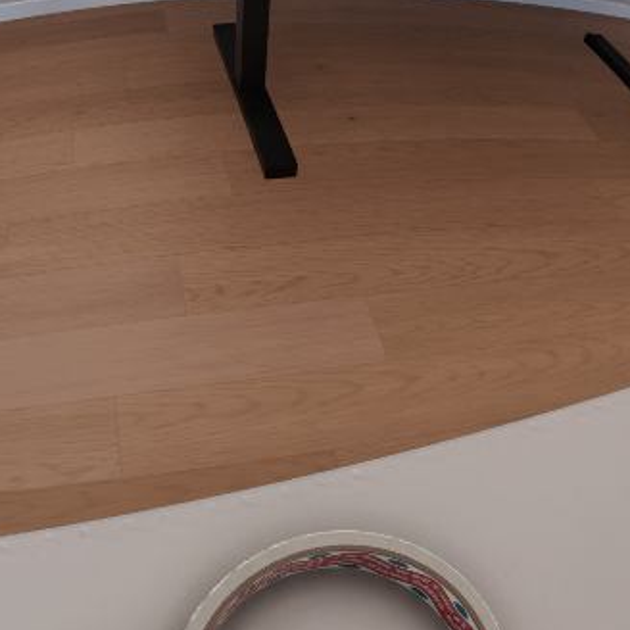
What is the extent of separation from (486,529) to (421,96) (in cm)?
160.0

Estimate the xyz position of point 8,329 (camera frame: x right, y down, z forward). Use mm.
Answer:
(-539, 21, 1057)

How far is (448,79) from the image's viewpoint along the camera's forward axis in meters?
1.721

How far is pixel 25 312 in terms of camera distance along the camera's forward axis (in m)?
1.084

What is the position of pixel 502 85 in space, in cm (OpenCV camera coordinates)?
(55.4, -65.2, 175.1)

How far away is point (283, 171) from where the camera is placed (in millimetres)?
1358

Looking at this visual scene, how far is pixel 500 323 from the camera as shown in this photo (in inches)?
47.95

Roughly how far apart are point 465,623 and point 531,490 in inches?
2.29

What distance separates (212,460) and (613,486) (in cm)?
82.2

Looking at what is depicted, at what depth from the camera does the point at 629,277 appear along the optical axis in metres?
1.358

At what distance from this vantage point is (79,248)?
46.76 inches

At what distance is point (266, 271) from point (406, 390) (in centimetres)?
34.2

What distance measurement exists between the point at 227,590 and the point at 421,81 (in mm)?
1722

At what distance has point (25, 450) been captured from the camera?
92.9 cm

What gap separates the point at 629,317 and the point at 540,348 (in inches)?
10.33

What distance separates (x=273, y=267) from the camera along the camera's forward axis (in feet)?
3.999

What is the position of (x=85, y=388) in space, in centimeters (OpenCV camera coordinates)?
(-37.4, 12.0, 101.1)

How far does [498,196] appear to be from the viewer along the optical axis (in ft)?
4.728
